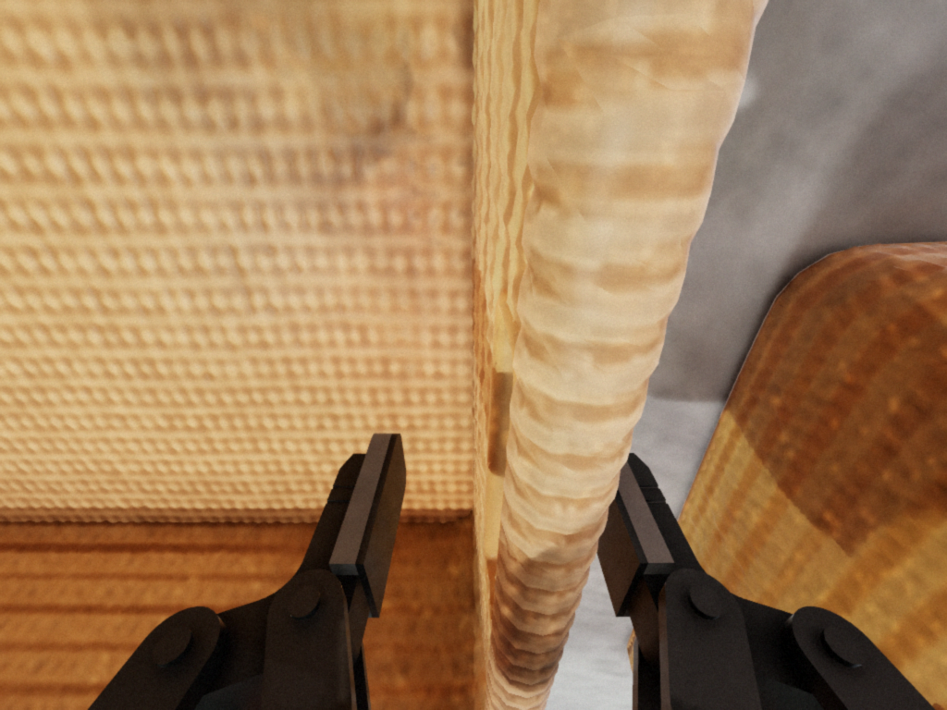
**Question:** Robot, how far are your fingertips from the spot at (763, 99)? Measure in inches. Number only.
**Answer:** 6.0

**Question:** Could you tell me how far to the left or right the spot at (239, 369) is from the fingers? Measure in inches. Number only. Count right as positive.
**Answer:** -4.6

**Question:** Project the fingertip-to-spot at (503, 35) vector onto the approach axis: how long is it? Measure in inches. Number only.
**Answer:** 0.5

